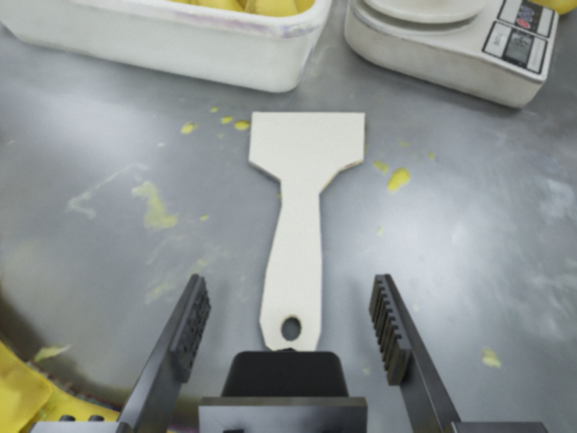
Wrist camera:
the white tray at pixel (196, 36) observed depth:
0.272 metres
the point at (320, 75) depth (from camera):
0.324 metres
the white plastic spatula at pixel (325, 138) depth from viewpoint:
0.266 metres
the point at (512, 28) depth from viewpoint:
0.297 metres
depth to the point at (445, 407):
0.087 metres
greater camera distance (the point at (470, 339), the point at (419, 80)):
the point at (419, 80)
